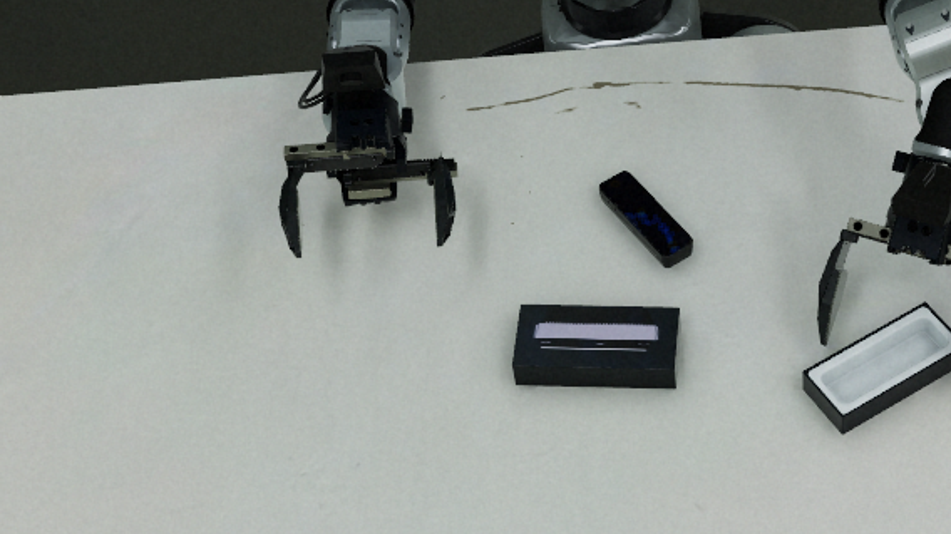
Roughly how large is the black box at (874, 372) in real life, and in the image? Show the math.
Actual size ≈ 10.7 cm
Edges: (817, 406), (950, 328)
Apparent size = √((950 - 817)² + (406 - 328)²) = 154 px
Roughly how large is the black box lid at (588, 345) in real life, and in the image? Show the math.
Actual size ≈ 11.2 cm
Edges: (516, 344), (679, 348)
Apparent size = √((679 - 516)² + (348 - 344)²) = 163 px
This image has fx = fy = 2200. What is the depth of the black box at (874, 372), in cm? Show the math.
Distance from the camera = focal length · actual size / apparent size = 2200 · 10.7 / 154 = 152.9 cm
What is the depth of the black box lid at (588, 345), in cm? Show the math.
Distance from the camera = focal length · actual size / apparent size = 2200 · 11.2 / 163 = 151.2 cm
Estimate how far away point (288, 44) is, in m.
2.857
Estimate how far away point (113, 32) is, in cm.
289.2
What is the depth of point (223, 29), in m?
2.883
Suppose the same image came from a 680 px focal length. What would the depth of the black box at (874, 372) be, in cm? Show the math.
Distance from the camera = focal length · actual size / apparent size = 680 · 10.7 / 154 = 47.2 cm
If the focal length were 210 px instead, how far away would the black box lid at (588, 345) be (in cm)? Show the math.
Distance from the camera = focal length · actual size / apparent size = 210 · 11.2 / 163 = 14.4 cm
